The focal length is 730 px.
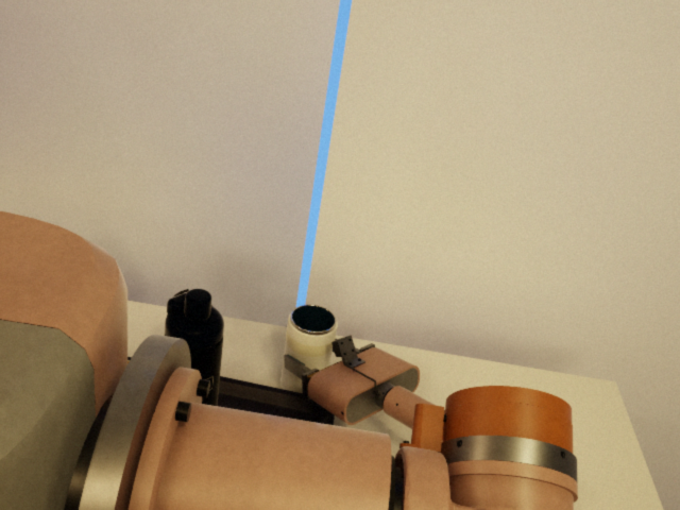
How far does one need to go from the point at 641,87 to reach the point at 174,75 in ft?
2.42

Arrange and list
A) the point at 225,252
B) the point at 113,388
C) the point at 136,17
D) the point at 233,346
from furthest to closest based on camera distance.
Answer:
the point at 225,252 > the point at 233,346 > the point at 136,17 > the point at 113,388

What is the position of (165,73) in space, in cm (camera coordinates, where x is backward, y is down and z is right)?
(-118.3, -29.3, -28.2)

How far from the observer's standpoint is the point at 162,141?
1.24 meters

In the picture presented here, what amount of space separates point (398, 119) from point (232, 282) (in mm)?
447

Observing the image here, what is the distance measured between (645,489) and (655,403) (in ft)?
1.32

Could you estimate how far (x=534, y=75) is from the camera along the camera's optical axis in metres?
1.14

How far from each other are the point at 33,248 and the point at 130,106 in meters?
0.87

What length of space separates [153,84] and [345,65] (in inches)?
12.42

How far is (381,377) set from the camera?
3.369ft

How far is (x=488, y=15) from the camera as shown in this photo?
1103 millimetres

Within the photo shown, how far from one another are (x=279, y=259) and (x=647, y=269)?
662mm

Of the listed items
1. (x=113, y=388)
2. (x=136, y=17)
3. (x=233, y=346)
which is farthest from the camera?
(x=233, y=346)

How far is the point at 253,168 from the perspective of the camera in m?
1.26

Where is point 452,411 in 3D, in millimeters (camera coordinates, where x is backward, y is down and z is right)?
(-423, 91, 65)

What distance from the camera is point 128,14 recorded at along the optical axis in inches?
44.74

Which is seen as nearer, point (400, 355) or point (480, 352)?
point (400, 355)

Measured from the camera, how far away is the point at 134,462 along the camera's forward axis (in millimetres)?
340

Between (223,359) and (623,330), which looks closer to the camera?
(223,359)

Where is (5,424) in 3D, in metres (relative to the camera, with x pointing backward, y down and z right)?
(-0.298, 0.069, -0.136)

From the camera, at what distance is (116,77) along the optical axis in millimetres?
1188

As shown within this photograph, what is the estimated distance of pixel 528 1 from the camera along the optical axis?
3.570 ft
